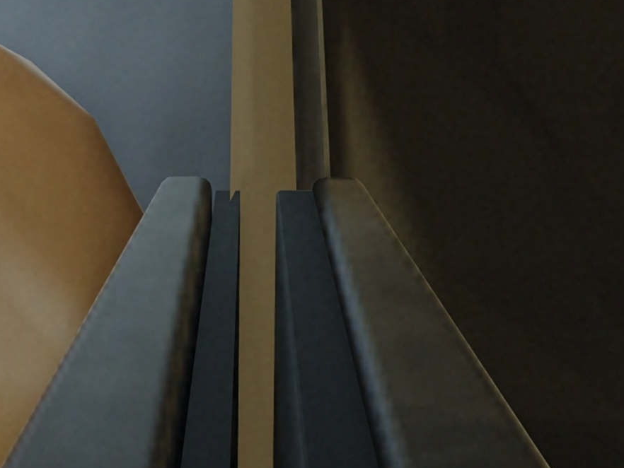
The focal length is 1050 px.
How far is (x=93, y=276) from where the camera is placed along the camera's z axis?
0.107m

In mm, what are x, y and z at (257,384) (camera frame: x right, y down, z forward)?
(-5, 13, 89)

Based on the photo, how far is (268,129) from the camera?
11.6cm

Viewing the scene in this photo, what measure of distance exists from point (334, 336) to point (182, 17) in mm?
156

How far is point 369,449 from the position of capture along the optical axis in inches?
1.74

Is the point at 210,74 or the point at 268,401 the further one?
the point at 210,74

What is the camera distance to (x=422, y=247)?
169mm

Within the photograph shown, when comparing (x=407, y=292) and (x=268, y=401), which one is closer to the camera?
(x=407, y=292)

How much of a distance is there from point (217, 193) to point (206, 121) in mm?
104

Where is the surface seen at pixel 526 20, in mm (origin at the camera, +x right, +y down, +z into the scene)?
(40, -39, 198)

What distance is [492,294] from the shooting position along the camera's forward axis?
16.4 cm

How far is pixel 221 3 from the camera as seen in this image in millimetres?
205

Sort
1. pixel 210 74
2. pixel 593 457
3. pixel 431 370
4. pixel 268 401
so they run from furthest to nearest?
1. pixel 210 74
2. pixel 593 457
3. pixel 268 401
4. pixel 431 370

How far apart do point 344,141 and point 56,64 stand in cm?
5.7

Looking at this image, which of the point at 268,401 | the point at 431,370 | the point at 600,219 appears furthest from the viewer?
the point at 600,219

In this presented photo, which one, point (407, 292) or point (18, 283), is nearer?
point (407, 292)

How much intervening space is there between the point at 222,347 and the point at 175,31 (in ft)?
0.504

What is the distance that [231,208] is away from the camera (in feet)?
0.268

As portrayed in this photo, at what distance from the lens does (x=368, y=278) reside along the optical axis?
6.3 centimetres

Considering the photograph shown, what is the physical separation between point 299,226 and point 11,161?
0.045 m

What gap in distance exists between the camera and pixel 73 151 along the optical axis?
114 millimetres

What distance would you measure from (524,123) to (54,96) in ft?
0.307

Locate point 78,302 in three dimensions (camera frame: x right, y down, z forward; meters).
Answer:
(-0.023, 0.007, 0.104)
